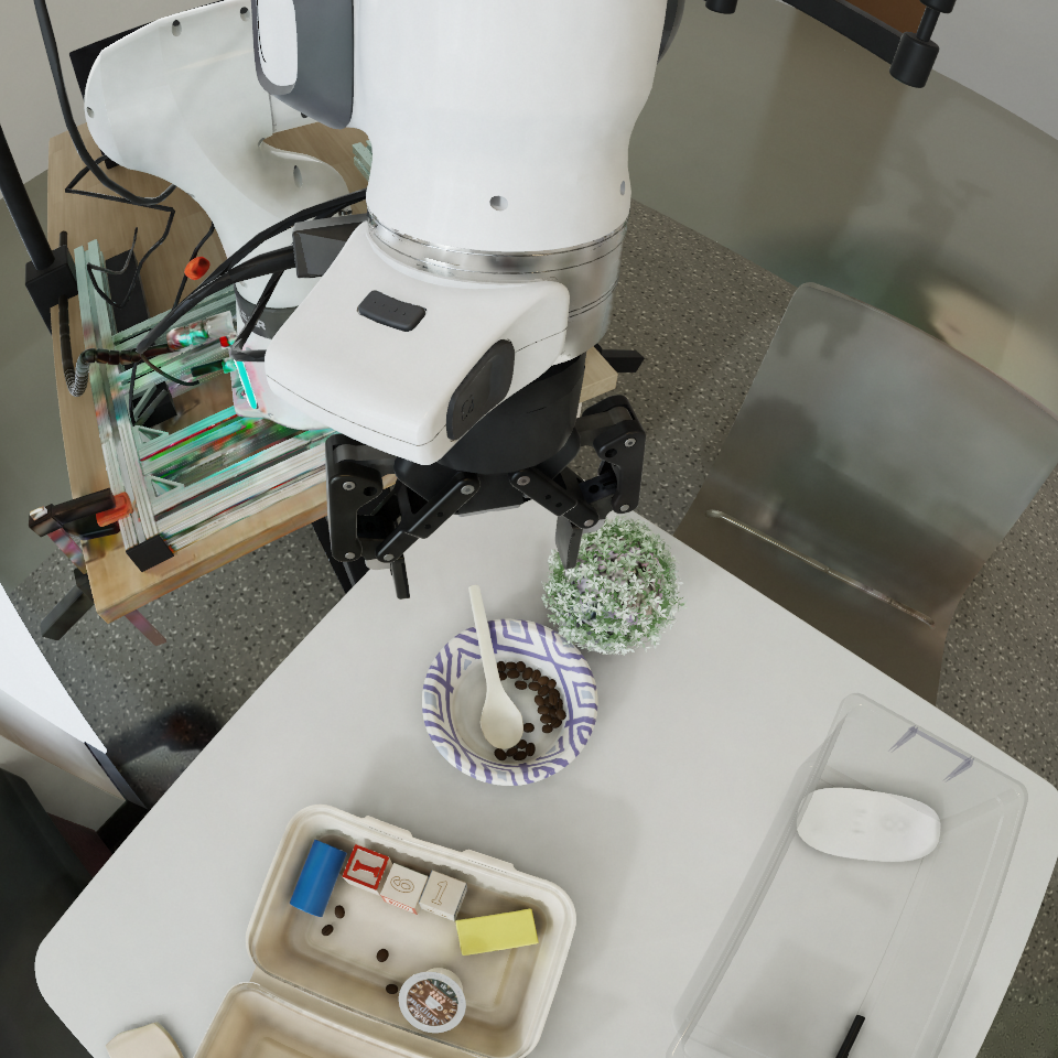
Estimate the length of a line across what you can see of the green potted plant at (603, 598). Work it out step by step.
Real size ≈ 11.7 cm
Endpoints: (560, 624), (675, 557)
Size in the image = sqrt((675 - 560)^2 + (624 - 557)^2) = 133 px
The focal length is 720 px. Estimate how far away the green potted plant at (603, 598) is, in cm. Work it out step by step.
Distance from the camera = focal length * real size / size in the image = 720 * 11.7 / 133 = 63.3 cm
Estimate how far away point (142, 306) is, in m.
0.747
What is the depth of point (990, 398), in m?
0.886
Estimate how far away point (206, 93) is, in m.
0.354
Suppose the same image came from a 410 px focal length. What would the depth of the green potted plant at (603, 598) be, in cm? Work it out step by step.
Distance from the camera = focal length * real size / size in the image = 410 * 11.7 / 133 = 36.1 cm
